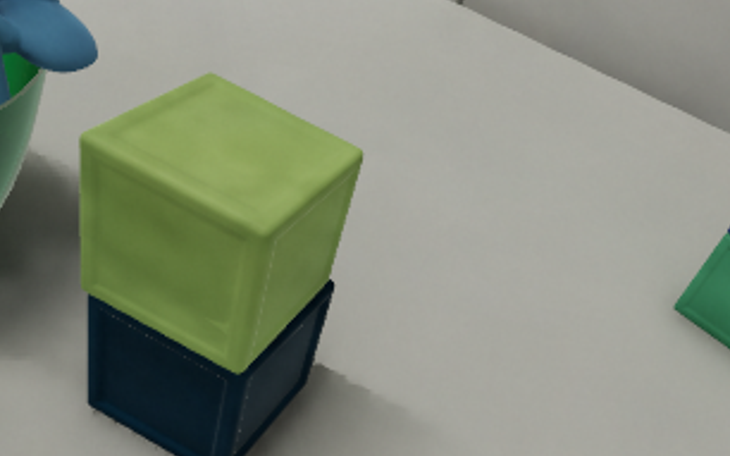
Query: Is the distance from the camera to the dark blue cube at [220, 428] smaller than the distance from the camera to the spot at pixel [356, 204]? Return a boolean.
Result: true
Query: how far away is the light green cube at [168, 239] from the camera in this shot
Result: 0.196 m
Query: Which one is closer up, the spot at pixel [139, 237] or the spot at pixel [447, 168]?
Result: the spot at pixel [139, 237]
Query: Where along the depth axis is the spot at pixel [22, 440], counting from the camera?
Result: 0.243 m
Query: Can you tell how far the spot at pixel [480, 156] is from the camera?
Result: 0.462 m
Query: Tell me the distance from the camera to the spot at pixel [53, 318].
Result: 0.285 m
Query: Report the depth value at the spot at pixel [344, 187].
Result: 0.218 m
